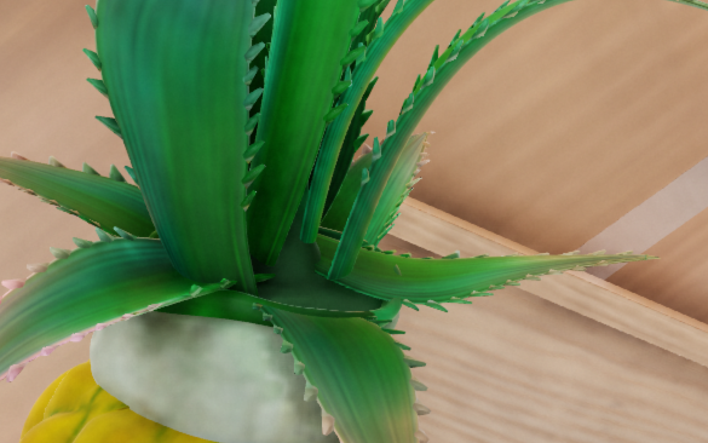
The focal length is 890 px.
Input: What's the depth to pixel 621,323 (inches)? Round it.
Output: 8
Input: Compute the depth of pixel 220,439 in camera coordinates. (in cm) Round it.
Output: 8
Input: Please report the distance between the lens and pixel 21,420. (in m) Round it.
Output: 0.23
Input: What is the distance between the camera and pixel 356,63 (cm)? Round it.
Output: 8
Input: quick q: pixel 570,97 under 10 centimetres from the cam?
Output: No.
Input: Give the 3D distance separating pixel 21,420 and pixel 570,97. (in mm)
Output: 162
